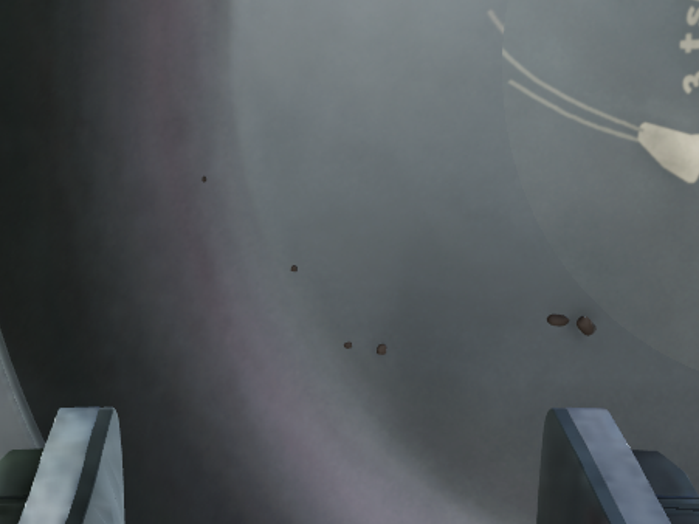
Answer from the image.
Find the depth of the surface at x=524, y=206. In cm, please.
23.1 cm
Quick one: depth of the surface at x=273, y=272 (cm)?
23.3 cm
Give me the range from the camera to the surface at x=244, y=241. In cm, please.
23.0 cm
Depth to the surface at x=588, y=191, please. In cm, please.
23.1 cm
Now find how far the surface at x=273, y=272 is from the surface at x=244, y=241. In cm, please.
0.8 cm
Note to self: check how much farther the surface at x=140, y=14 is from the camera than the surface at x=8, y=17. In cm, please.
2.9 cm
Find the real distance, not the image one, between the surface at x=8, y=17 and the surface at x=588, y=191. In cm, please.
10.7 cm
